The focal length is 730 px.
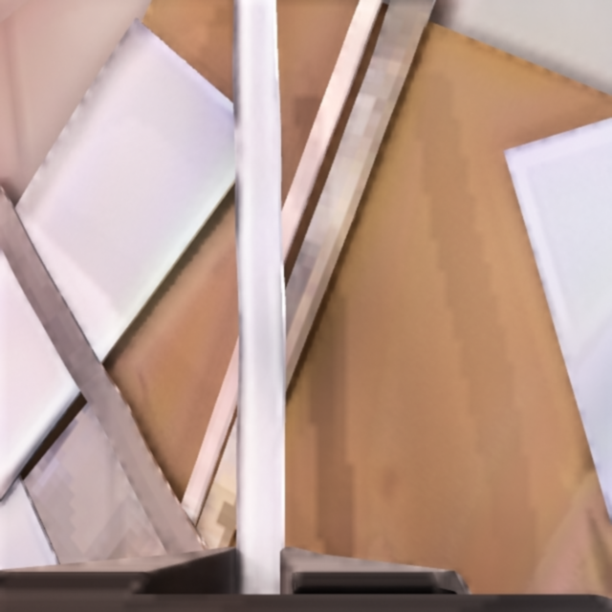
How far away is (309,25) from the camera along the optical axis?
0.215 metres

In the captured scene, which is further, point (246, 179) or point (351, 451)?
point (351, 451)

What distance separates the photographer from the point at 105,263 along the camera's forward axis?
9.19 inches

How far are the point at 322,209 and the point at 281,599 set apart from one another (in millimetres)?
145

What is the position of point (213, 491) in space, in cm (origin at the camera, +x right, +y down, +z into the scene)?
(-2.7, 5.5, 21.4)

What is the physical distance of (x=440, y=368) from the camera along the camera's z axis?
0.632ft

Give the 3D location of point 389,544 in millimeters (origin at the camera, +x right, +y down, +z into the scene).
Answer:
(22, 64, 194)

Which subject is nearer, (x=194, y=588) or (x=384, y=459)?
(x=194, y=588)

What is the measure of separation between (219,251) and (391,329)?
0.195 feet

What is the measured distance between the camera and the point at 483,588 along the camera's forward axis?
0.604 ft

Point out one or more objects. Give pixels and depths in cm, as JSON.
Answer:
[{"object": "long narrow strip", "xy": [263, 386], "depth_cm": 14.9}, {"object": "long thin strip", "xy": [323, 116], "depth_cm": 20.7}]

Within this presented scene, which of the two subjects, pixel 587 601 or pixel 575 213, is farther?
pixel 575 213

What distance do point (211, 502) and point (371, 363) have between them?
0.064 meters

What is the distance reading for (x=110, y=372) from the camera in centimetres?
23.3

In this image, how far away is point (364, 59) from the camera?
0.208 meters

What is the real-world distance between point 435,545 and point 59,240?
0.498 ft

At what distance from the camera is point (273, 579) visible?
14.0 cm

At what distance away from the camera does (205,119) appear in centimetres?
22.3
